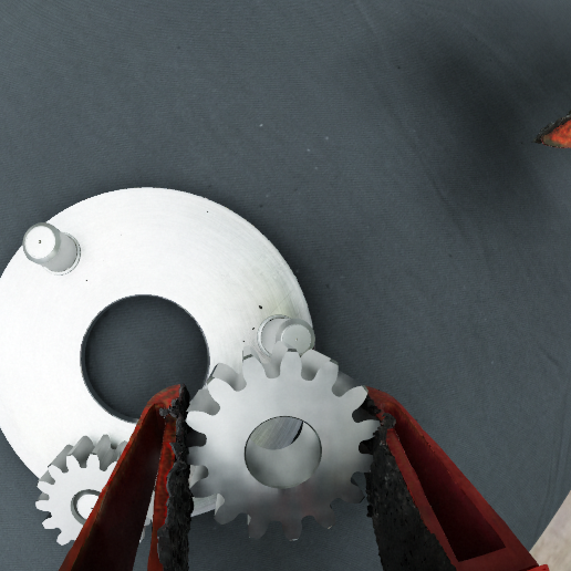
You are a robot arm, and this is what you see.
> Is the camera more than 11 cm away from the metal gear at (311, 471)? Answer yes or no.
no
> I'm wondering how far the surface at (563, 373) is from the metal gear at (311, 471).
roughly 22.0 cm
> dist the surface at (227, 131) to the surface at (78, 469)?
roughly 14.9 cm
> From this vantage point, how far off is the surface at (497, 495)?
roughly 19.8 cm
